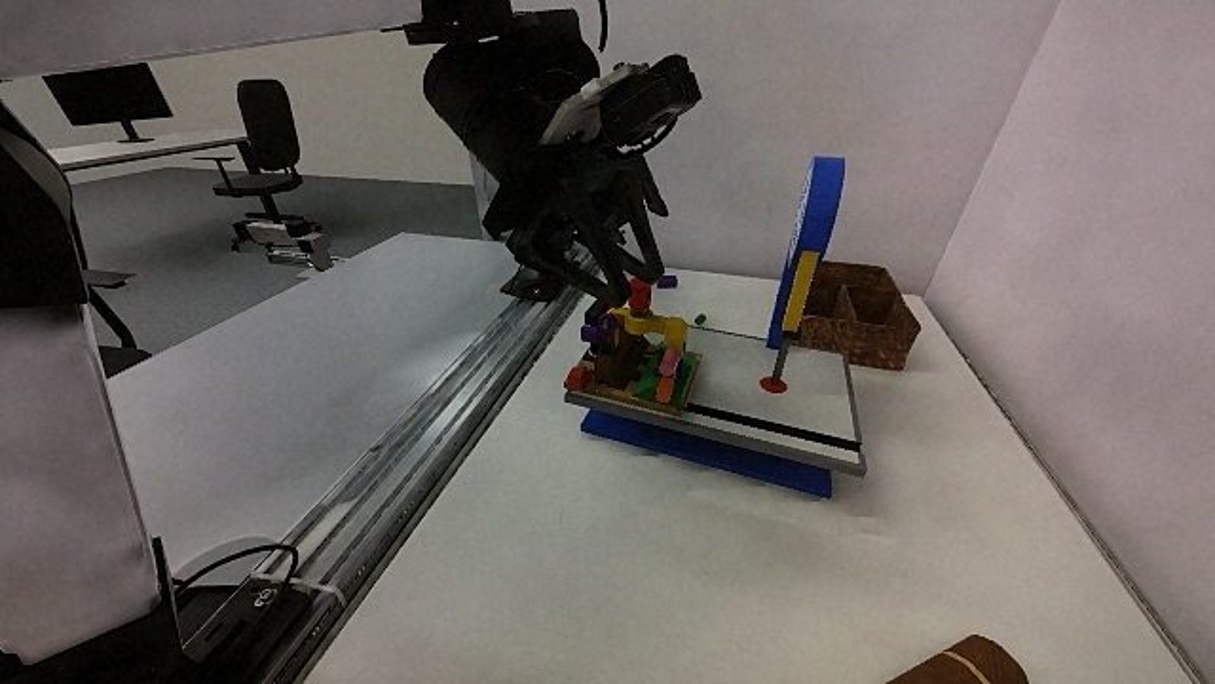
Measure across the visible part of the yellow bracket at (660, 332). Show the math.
Physical size ≈ 8.4 cm
Edges: (617, 325), (686, 337)
Apparent size = √((686 - 617)² + (337 - 325)²) = 70 px
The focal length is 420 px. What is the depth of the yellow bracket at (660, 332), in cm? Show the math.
Depth = focal length × physical size / apparent size = 420 × 8.4 / 70 = 50.4 cm
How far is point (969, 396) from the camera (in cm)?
64.4
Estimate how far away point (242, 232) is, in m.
1.049
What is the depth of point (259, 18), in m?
0.195
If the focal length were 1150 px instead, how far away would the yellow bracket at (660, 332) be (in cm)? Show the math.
Depth = focal length × physical size / apparent size = 1150 × 8.4 / 70 = 138.0 cm
